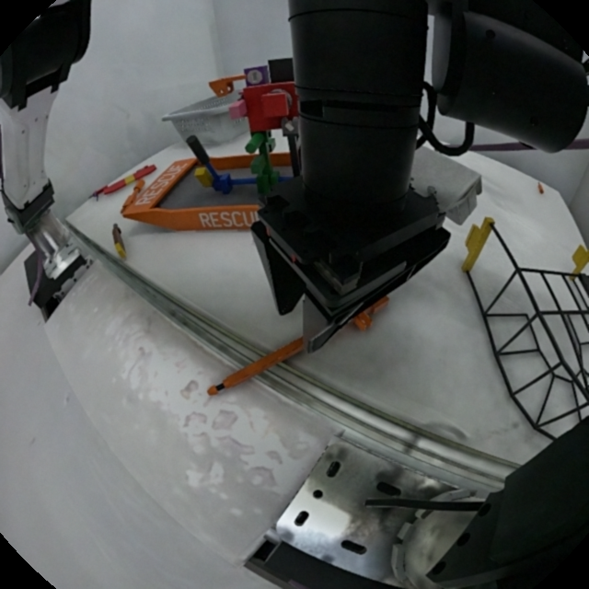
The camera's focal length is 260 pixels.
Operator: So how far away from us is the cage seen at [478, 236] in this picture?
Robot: 22.1 centimetres.
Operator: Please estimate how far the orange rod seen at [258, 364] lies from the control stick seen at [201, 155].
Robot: I'd say 27.5 centimetres.
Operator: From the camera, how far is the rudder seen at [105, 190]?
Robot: Roughly 49.5 centimetres.
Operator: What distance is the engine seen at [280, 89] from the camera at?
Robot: Estimated at 23.2 centimetres.
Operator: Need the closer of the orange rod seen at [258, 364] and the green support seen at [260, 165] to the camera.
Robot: Pretty sure it's the orange rod.
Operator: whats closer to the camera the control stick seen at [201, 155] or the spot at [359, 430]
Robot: That would be the spot at [359, 430].
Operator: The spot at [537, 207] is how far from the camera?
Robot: I'd say 35.1 centimetres.
